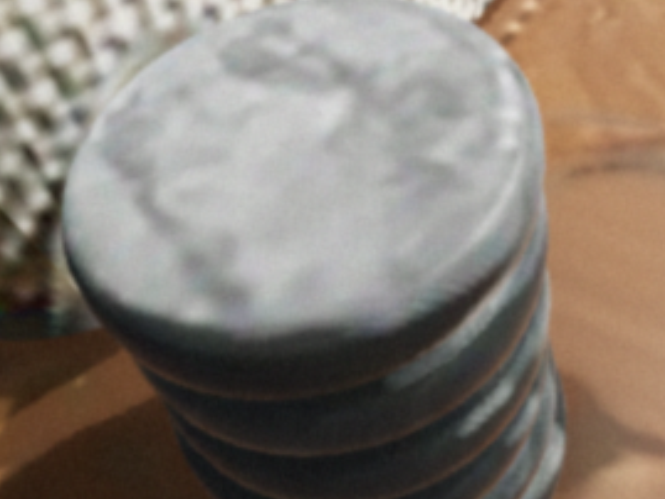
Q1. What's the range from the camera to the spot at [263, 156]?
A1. 12.2 cm

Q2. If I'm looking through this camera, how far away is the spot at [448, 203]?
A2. 10.8 cm

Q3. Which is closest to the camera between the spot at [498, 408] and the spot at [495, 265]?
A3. The spot at [495, 265]

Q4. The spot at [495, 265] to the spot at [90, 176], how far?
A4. 6.9 cm

